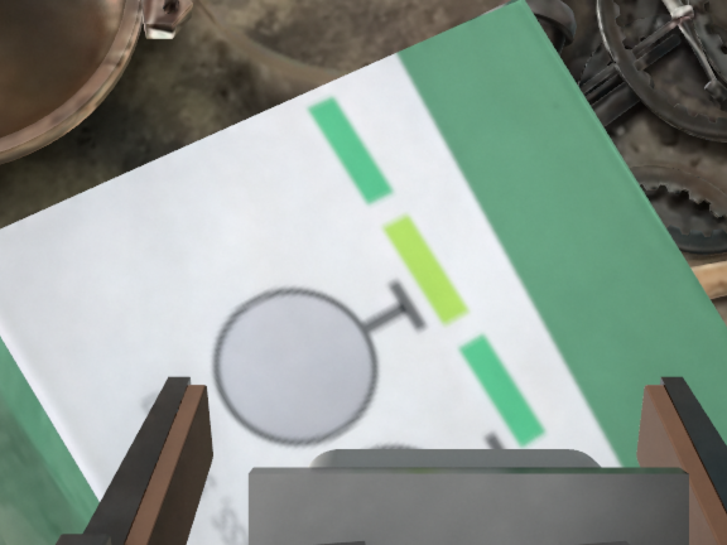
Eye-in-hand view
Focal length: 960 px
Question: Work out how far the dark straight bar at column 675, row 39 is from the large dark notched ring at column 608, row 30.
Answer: My estimate is 39 millimetres.

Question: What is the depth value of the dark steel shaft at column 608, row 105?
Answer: I'd estimate 409 millimetres.

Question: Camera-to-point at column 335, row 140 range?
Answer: 252 millimetres.

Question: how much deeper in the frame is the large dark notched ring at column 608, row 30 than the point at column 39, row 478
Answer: The large dark notched ring at column 608, row 30 is farther by 171 millimetres.

